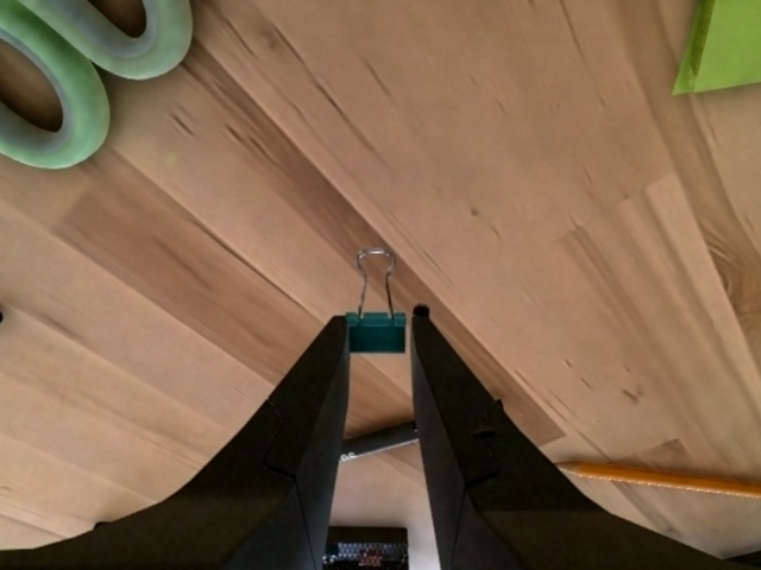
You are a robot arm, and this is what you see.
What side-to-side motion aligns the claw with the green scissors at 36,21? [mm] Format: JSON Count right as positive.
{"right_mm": -83}
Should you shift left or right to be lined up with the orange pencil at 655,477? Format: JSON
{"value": "right"}
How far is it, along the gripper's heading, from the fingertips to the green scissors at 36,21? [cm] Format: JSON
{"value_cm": 3.8}
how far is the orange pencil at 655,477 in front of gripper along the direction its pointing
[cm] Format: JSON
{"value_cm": 4.5}
